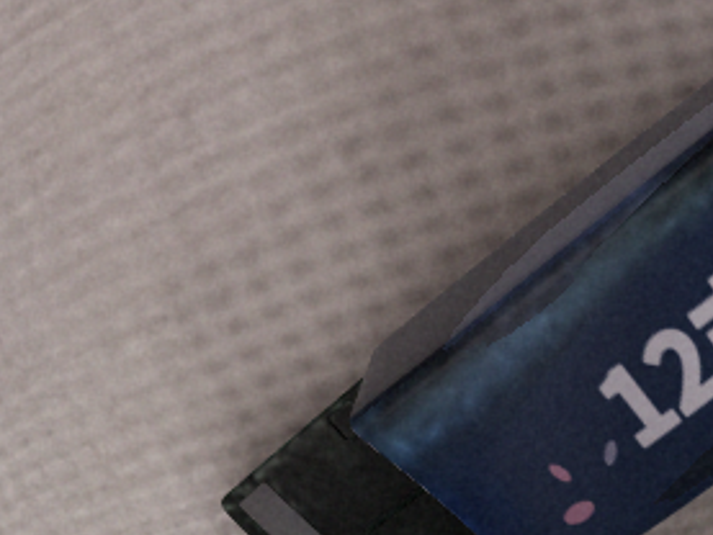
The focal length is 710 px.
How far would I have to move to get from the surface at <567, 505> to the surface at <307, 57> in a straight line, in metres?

0.118 m

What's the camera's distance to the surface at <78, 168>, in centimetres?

18.0 cm

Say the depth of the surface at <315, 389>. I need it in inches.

7.2 in

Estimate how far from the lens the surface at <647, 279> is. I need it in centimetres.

11.2 cm

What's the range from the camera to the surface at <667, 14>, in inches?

6.0 in

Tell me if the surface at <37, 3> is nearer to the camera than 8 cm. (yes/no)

No

